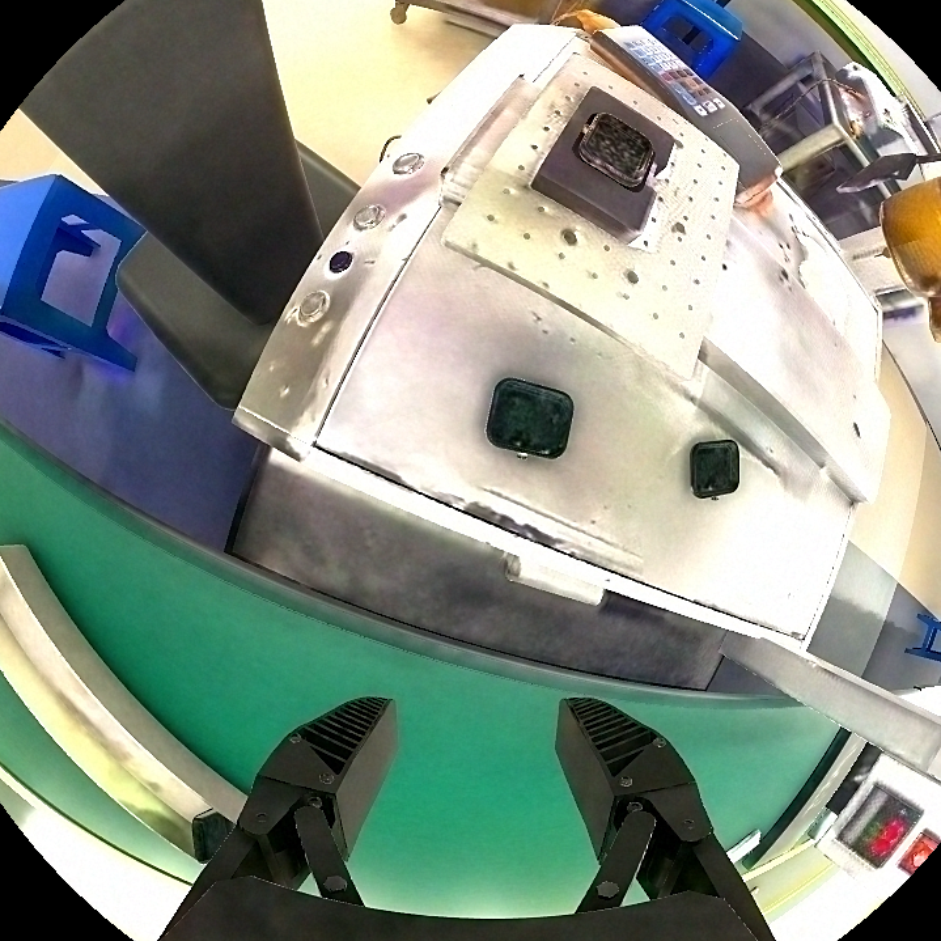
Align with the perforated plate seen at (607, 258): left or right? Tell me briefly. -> Right, that's it.
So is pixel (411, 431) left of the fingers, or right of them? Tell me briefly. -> left
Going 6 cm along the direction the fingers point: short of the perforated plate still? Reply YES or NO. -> NO
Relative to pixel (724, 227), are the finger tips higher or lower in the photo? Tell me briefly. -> In the photo, the finger tips appear lower than pixel (724, 227).
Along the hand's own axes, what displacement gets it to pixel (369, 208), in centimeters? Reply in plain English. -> Should be 6.8 cm to the left, 25.8 cm up and 5.5 cm forward.
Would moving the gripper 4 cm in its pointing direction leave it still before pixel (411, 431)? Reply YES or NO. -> YES
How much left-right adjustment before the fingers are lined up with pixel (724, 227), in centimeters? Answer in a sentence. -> It comes to 15.9 cm to the right.
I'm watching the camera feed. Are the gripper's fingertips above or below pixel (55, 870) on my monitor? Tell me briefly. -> The gripper's fingertips appear above pixel (55, 870) in the shot.
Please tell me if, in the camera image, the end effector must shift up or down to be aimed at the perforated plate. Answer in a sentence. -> Move the hand up.
